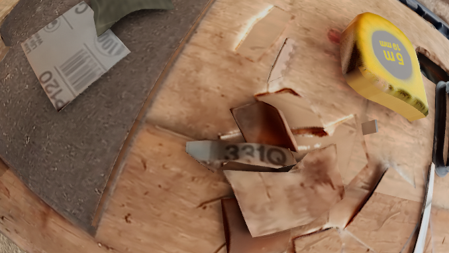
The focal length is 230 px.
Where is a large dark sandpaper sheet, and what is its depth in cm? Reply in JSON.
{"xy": [49, 140], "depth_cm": 13.8}
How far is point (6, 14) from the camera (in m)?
0.16
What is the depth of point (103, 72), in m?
0.15
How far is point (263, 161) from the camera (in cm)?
14.6
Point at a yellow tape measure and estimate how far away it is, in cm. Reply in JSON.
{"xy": [396, 65], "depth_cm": 13.8}
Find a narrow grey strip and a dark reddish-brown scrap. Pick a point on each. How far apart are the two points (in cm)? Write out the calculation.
Narrow grey strip: at (252, 155), depth ≈ 14.7 cm
Dark reddish-brown scrap: at (251, 121), depth ≈ 15.4 cm
Offset across the image ≈ 2.2 cm
Depth offset = 15.4 - 14.7 = 0.7 cm
Total distance = sqrt(offset across the image^2 + depth offset^2) = sqrt(2.2^2 + 0.7^2) = 2.3 cm
